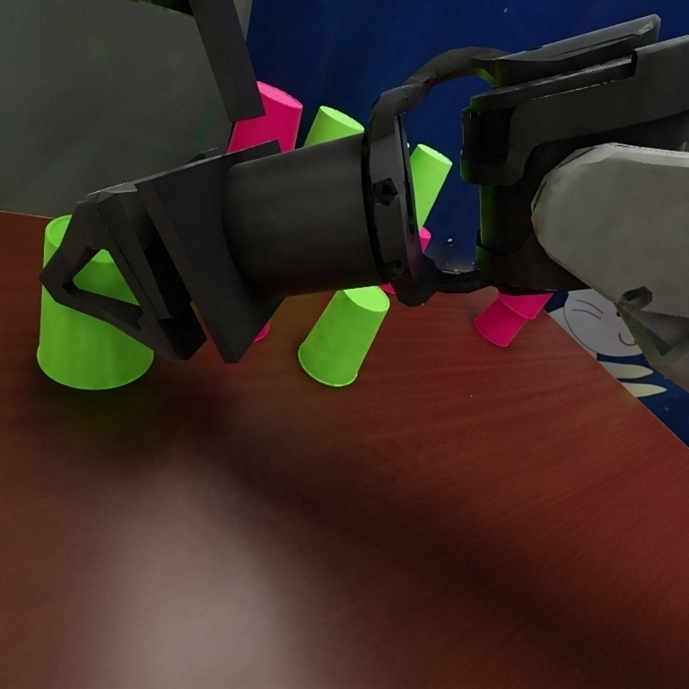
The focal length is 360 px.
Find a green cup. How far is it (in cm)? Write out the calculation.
Location: (322, 357)
Edge pixels: (318, 320), (370, 344)
Size in pixels = sqrt((370 - 318)**2 + (344 - 320)**2) = 57 px
Real size ~ 4.8 cm
Distance = focal length * real size / size in pixels = 360 * 4.8 / 57 = 30.3 cm
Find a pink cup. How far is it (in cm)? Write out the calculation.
Location: (493, 329)
Edge pixels: (484, 311), (515, 335)
Size in pixels = sqrt((515 - 484)**2 + (335 - 311)**2) = 39 px
Real size ~ 5.4 cm
Distance = focal length * real size / size in pixels = 360 * 5.4 / 39 = 49.8 cm
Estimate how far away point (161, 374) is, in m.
0.259
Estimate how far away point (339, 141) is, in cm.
12.6
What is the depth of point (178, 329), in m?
0.148
